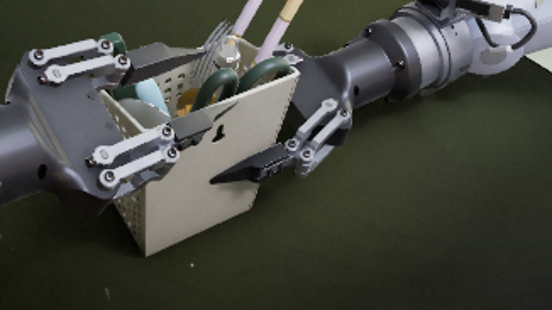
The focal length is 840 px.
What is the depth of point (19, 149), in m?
0.406
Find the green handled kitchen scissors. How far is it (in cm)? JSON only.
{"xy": [236, 87], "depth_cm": 53.5}
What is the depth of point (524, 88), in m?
0.810
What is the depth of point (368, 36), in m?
0.695
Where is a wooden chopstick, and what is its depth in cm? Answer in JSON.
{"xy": [270, 48], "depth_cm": 57.8}
